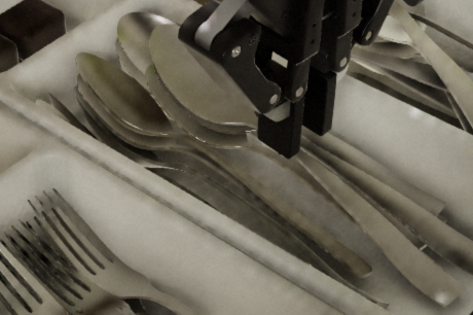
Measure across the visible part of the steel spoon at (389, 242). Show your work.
Actual size ≈ 8.6 cm
Opposite edges: (314, 177), (455, 299)
Size in pixels = √((455 − 314)² + (299 − 177)²) = 186 px
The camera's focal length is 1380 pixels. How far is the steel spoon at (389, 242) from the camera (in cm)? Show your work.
Depth = focal length × actual size ÷ size in pixels = 1380 × 8.6 ÷ 186 = 63.8 cm
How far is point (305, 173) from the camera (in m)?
0.68
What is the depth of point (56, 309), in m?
0.61
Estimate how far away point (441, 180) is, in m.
0.66
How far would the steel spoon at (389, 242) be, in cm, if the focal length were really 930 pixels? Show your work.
Depth = focal length × actual size ÷ size in pixels = 930 × 8.6 ÷ 186 = 43.0 cm
